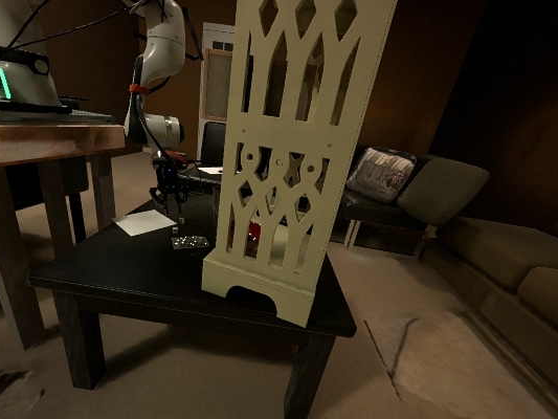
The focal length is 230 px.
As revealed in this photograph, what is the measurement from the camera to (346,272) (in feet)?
5.301

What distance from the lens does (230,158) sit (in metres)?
0.460

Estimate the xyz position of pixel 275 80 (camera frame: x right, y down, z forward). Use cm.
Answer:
(-1.0, -24.1, 43.4)

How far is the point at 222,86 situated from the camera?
1.407 ft

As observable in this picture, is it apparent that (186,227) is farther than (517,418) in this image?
No

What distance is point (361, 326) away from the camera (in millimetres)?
1193

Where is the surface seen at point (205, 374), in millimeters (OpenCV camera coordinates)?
(-270, 589, 811)

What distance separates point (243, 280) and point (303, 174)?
0.279 metres

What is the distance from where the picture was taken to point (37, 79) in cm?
62.2

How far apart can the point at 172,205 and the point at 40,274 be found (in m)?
0.549

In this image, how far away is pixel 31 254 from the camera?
1165mm

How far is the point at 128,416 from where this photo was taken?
2.133 ft

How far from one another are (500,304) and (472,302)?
0.162 m

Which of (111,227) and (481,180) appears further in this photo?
(481,180)

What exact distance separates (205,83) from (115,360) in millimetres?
965

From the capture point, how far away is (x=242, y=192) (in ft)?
5.757

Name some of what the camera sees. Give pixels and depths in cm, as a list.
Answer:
- white paper (130,226): 78.2 cm
- small clear bag (178,243): 73.8 cm
- cream shelf (277,262): 59.1 cm

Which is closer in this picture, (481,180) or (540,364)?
(540,364)
